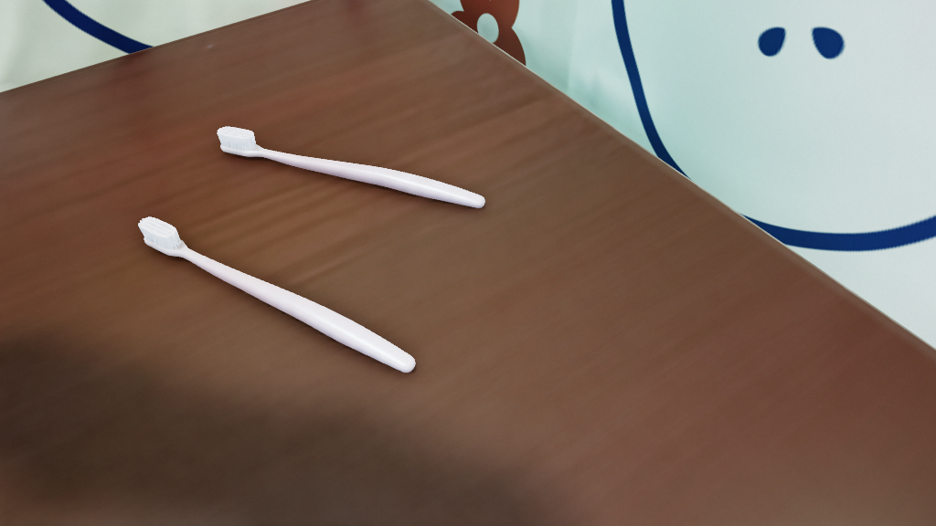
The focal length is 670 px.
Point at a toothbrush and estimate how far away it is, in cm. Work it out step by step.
Pixel: (392, 179)
Edge pixels: (218, 136), (482, 196)
Span in pixels = √((482 - 218)² + (196 - 136)²) = 271 px
Physical span ≈ 18.0 cm
Distance = focal length × physical span / span in pixels = 670 × 18.0 / 271 = 44.5 cm
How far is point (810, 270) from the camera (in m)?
0.360
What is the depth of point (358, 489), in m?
0.282
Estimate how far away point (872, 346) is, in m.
0.325
